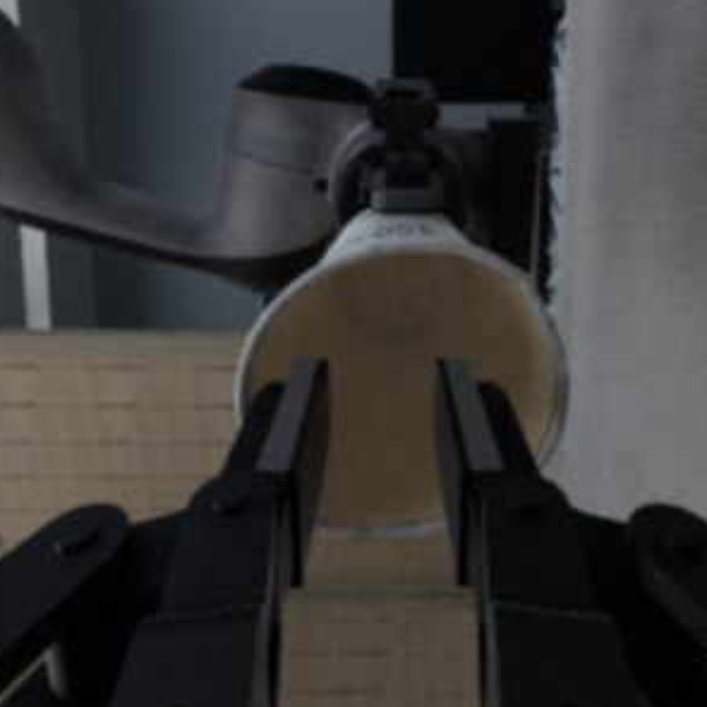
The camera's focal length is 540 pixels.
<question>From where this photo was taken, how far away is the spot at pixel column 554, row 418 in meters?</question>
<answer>Approximately 0.128 m.</answer>
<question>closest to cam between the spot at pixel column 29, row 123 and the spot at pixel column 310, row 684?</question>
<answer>Pretty sure it's the spot at pixel column 29, row 123.</answer>
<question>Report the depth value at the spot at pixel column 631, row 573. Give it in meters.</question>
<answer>0.080 m.</answer>
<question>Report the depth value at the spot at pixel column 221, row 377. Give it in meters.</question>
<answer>0.904 m.</answer>
